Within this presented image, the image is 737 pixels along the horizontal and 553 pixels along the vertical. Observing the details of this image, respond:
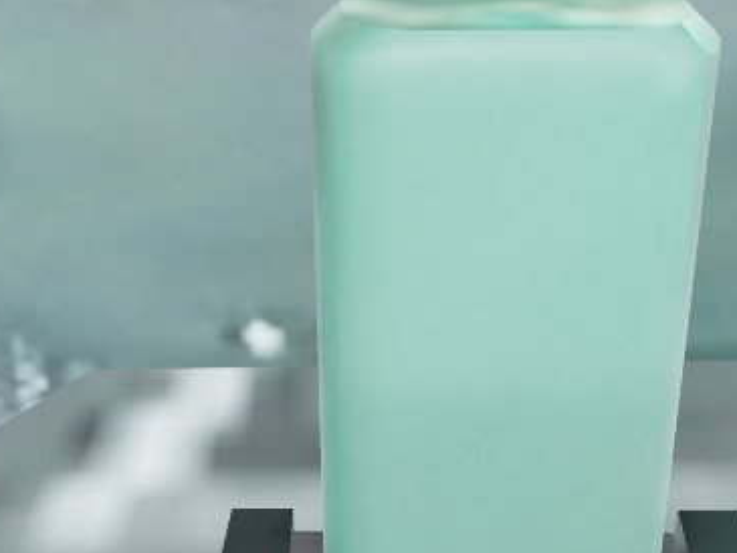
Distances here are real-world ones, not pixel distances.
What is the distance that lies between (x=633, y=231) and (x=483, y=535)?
21mm

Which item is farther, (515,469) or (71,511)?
(71,511)

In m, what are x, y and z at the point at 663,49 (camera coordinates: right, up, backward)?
(0.014, 0.011, -0.069)

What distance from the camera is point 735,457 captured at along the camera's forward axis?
22.8 centimetres

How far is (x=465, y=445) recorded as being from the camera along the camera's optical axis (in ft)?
0.258

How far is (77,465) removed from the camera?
22.6 centimetres

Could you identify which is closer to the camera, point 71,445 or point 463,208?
point 463,208

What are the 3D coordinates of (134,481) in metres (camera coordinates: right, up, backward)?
(-0.037, -0.032, -0.221)

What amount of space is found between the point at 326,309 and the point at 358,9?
0.053 ft

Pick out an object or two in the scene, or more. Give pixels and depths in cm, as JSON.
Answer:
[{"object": "green rectangular block", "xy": [443, 237], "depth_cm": 7.3}]

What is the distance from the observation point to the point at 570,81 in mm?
69

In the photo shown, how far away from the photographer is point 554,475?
0.080 metres

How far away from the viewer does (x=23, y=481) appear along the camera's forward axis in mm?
221

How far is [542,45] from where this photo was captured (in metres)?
0.069

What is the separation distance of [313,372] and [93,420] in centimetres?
4.1

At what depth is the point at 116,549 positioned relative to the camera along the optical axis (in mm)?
203

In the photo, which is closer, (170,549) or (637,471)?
(637,471)
